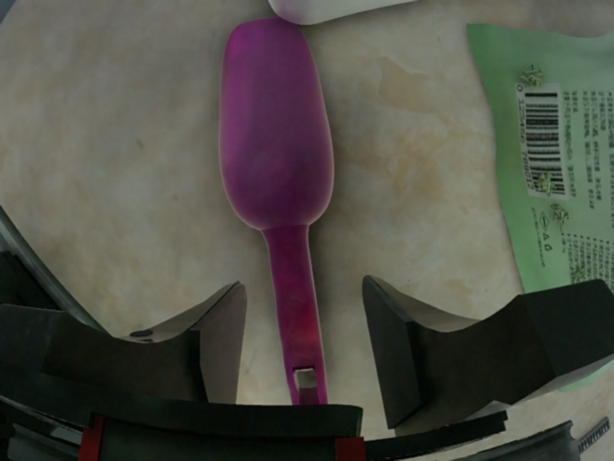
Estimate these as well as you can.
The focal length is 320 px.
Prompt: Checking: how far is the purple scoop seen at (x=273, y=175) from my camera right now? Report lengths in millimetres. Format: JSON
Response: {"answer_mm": 127}

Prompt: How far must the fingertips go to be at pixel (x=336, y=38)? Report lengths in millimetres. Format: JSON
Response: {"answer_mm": 132}

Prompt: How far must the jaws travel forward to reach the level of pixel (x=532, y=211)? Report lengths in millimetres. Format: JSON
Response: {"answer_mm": 26}

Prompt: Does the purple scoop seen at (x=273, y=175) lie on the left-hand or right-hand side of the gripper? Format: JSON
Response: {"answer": "left"}

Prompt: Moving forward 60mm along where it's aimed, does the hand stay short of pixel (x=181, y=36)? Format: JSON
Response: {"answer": true}

